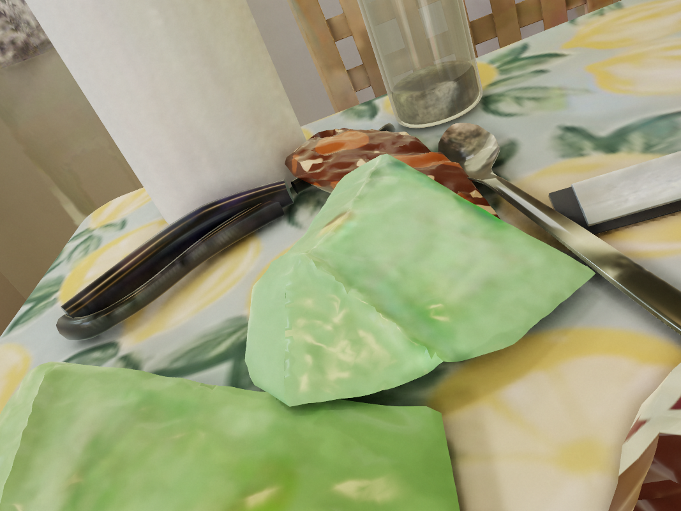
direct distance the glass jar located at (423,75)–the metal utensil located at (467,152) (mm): 56
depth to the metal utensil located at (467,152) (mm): 249
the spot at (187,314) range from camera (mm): 230
